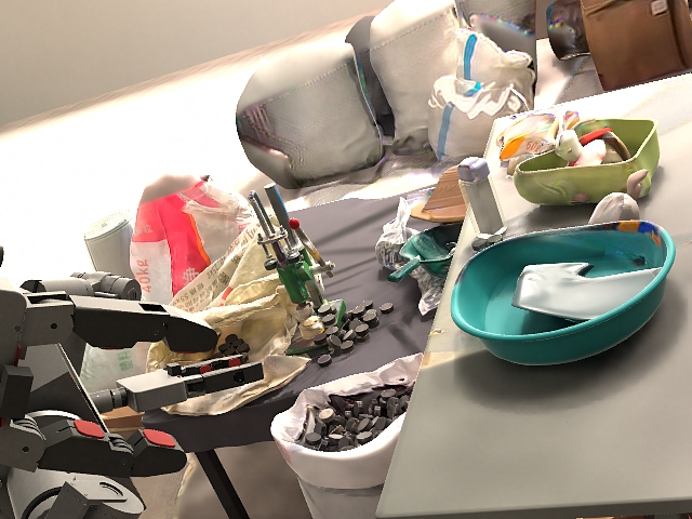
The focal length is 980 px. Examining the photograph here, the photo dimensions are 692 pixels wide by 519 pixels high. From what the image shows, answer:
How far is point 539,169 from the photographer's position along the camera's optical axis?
85.66 inches

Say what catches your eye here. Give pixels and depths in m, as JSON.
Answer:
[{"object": "drinking bottle", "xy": [479, 213], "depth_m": 2.092}, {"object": "teal plastic utensil", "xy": [421, 253], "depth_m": 2.482}, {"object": "green hand press", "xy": [302, 342], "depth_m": 2.377}]

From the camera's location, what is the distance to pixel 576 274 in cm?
178.2

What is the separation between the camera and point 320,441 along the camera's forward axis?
209.0 centimetres

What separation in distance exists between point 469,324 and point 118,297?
73.9 cm

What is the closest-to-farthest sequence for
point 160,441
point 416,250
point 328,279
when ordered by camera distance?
point 160,441
point 416,250
point 328,279

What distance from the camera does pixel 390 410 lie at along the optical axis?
206.9cm

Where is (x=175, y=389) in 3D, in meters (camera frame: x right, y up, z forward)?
(-0.366, -0.280, 2.111)

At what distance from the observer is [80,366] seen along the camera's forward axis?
6.753ft

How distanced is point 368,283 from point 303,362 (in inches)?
13.98

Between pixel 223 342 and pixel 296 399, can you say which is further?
pixel 223 342

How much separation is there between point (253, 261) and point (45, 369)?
1.324 m

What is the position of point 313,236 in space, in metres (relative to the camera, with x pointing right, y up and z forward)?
(-0.101, 0.071, 3.011)

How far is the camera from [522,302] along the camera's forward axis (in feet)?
5.650

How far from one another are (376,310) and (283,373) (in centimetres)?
29.6

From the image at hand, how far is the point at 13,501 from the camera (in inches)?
46.32

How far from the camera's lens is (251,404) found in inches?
89.32

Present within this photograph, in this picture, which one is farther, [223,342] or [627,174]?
[223,342]
